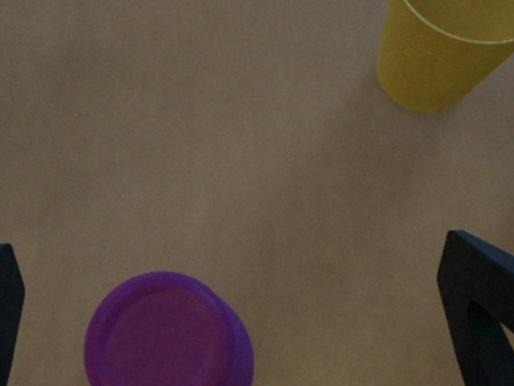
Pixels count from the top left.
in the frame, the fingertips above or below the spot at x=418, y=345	above
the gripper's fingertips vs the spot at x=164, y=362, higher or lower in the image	higher
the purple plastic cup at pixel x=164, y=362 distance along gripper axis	42 millimeters
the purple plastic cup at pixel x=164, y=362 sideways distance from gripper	23 millimeters left
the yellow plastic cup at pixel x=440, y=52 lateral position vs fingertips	104 millimeters right
